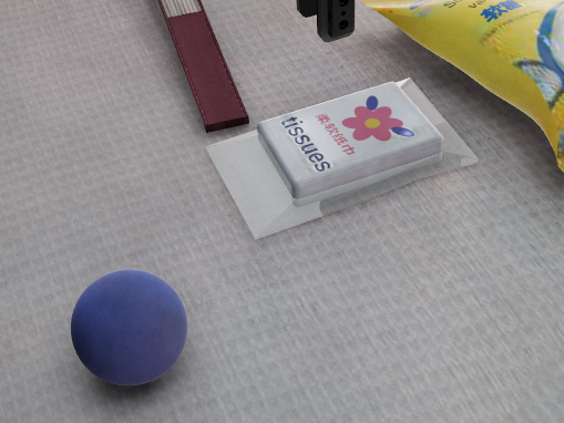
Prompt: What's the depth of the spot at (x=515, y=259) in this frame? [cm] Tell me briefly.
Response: Maybe 58.5 centimetres.

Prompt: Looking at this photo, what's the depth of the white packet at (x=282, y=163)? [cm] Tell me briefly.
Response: The white packet at (x=282, y=163) sits about 62.9 centimetres away.

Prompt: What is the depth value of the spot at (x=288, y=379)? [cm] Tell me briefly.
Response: It's 53.3 centimetres away.

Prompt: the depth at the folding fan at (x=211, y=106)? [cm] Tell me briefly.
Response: 69.7 centimetres.

